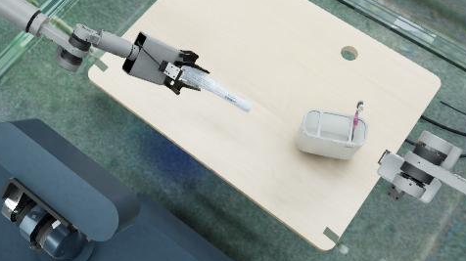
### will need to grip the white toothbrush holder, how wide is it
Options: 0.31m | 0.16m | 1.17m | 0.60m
0.16m

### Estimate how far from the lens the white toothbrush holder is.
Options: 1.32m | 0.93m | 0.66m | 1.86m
1.32m

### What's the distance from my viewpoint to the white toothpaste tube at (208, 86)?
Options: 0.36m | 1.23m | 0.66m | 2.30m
1.23m

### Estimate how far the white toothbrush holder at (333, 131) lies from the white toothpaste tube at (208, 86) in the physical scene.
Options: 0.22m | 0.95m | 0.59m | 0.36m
0.36m

